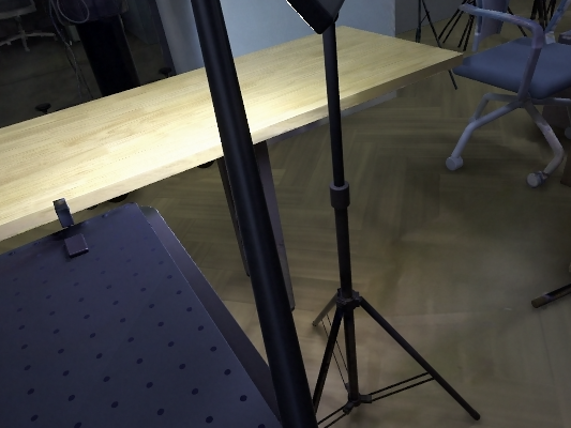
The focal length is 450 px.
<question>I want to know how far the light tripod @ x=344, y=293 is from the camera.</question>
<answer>86.9 centimetres</answer>
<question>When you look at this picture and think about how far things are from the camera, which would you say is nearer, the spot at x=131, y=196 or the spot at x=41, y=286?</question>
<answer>the spot at x=41, y=286</answer>
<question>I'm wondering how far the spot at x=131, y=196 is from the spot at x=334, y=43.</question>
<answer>175.4 centimetres</answer>
